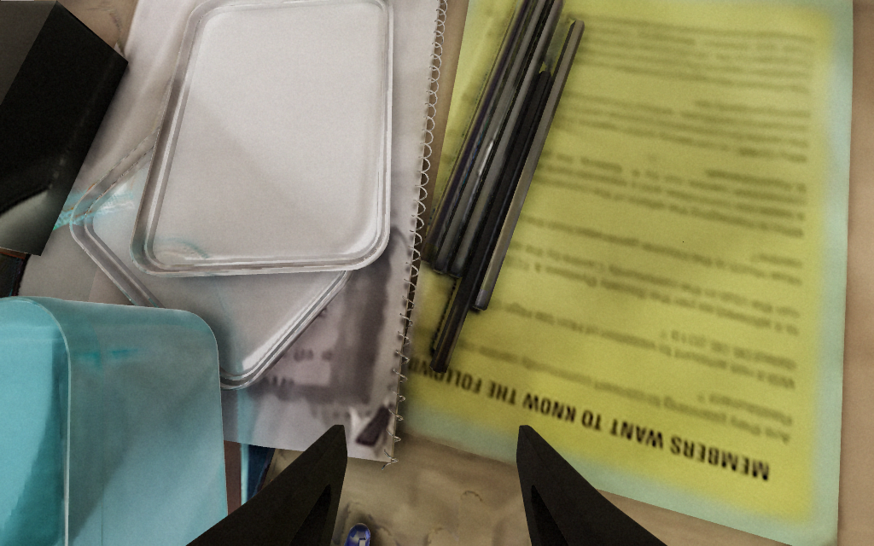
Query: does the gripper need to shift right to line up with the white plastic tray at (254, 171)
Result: Nope
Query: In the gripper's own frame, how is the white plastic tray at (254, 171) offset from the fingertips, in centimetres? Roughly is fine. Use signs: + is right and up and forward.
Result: [-9, 8, 10]
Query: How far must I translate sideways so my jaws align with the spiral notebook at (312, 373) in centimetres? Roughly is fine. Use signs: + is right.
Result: -6
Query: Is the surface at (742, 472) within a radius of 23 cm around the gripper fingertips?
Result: Yep
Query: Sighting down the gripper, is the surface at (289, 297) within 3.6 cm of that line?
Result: Nope
